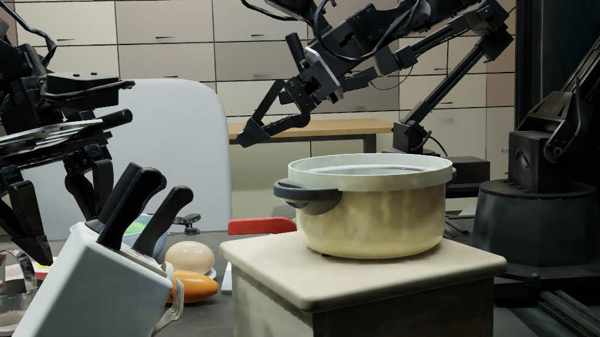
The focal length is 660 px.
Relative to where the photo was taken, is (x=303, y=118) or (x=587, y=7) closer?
(x=303, y=118)

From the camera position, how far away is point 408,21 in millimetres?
663

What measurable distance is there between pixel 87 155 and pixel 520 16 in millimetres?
705

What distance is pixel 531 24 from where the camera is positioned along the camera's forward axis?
3.376ft

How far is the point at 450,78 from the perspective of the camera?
1.234 m

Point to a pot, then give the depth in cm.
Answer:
(414, 220), 42.8 cm

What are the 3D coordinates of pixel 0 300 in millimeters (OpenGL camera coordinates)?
(-282, -125, -624)

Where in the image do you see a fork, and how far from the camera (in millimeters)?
(173, 316), 433 millimeters

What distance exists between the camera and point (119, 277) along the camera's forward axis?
16.31 inches

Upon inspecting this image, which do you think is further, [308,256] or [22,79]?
[22,79]

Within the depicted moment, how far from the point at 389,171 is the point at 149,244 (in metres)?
0.191

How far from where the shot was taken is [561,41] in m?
0.936

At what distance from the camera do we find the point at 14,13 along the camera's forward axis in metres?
0.651

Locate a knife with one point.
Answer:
(181, 192)

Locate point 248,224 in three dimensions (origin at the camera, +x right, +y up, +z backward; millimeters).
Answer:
(-58, -64, -745)

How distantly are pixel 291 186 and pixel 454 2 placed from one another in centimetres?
34.3

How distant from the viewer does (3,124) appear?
1.998 ft

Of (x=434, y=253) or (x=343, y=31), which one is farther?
(x=343, y=31)

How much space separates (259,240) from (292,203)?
66mm

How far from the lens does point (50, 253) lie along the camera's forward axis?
0.587m
